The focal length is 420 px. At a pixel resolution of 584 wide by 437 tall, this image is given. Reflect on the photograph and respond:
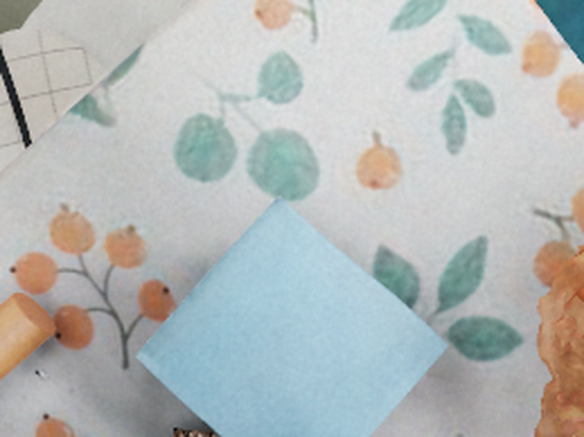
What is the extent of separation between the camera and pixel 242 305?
5.22 inches

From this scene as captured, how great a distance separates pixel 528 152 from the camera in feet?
0.804

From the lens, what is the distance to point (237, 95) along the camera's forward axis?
220 millimetres

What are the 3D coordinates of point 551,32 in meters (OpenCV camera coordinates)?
(0.108, -0.077, 0.257)

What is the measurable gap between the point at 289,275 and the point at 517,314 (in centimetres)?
14.2

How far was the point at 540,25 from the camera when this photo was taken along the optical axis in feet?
0.843

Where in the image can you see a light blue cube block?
(321, 345)

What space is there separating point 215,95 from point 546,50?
155 millimetres

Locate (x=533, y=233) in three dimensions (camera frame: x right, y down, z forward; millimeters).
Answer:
(105, 14, 238)

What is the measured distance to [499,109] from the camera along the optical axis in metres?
0.246

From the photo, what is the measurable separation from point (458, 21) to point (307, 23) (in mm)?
70

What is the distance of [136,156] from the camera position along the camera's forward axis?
0.203 meters

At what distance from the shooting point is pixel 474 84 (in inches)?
9.66

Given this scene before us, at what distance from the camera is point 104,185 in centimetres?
19.7
